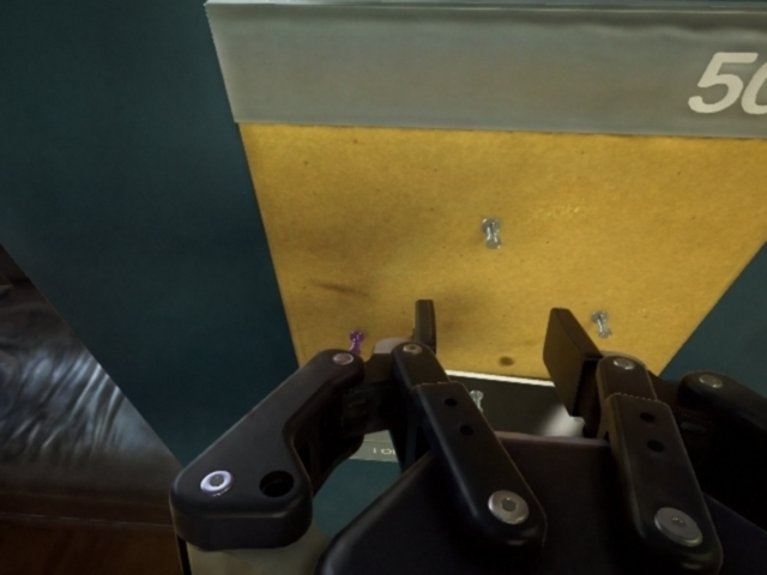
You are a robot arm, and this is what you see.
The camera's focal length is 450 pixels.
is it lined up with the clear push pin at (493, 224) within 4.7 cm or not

Yes

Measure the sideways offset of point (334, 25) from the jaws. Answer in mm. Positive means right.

-56

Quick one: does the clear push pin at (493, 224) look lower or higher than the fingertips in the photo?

Higher

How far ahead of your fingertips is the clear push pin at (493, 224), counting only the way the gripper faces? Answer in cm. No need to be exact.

4

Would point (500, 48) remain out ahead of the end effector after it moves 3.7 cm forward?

No

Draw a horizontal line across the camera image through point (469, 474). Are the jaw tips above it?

Yes

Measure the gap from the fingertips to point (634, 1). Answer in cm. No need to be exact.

12

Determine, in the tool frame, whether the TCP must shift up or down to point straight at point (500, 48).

up

